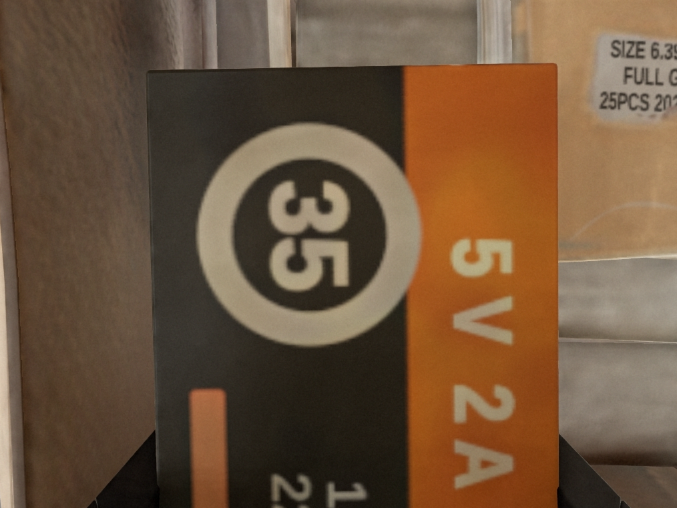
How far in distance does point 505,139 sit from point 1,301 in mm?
123

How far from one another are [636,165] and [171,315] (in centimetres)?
14.6

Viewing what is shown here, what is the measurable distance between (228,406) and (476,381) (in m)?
0.047

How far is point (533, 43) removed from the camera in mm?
152

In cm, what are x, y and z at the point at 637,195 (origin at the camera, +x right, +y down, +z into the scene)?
(9.5, -1.8, 15.4)

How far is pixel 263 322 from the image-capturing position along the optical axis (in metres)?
0.091

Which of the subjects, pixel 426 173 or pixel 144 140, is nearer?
pixel 426 173

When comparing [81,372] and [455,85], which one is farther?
[81,372]

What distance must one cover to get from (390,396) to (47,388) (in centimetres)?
8.5

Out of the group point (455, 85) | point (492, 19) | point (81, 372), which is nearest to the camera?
point (455, 85)

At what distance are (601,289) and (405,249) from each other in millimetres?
139

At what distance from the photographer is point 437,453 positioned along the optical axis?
9.2cm

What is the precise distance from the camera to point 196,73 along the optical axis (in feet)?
0.294

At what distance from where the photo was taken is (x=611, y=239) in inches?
6.05

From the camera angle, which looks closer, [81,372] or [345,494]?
[345,494]

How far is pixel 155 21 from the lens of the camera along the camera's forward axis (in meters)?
0.174

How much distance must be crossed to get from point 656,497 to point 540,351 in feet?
0.573

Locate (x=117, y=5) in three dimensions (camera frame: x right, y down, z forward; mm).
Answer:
(-68, -76, 150)

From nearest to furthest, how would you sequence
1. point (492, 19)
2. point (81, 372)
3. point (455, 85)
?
point (455, 85), point (81, 372), point (492, 19)

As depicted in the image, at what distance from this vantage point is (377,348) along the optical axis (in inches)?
3.59

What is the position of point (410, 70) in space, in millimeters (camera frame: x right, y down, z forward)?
(13, -34, 90)

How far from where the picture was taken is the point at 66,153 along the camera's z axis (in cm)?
12.5

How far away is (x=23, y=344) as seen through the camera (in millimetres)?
109
